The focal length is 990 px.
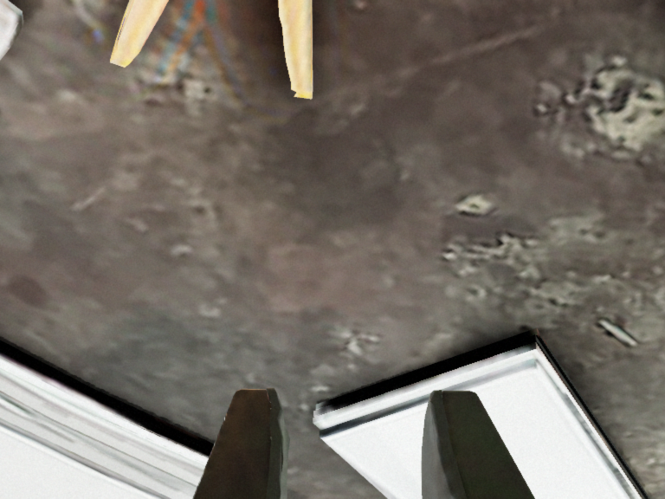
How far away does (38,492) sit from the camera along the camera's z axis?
0.230m

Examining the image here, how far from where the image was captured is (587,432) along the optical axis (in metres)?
0.227

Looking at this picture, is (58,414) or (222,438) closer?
(222,438)

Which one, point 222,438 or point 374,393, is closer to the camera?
point 222,438

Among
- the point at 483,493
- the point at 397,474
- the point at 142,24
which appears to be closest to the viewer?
the point at 483,493

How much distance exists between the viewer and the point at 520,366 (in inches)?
8.18

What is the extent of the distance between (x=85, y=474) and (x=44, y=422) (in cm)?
1.7

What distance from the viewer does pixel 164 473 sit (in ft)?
0.756

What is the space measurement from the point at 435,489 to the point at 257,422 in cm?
1.9

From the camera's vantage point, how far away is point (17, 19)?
0.147 m

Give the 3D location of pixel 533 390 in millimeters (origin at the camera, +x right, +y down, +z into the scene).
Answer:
(43, 30, 212)

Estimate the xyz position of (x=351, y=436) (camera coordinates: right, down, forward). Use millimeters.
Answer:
(4, 42, 224)

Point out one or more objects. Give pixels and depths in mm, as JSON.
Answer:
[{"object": "orange clip", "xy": [295, 54], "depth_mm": 144}]

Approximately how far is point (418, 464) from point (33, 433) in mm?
88

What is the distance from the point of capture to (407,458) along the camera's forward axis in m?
0.230

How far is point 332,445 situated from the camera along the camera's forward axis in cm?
22.6

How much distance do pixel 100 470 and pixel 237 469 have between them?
0.470ft

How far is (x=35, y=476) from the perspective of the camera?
22.5cm
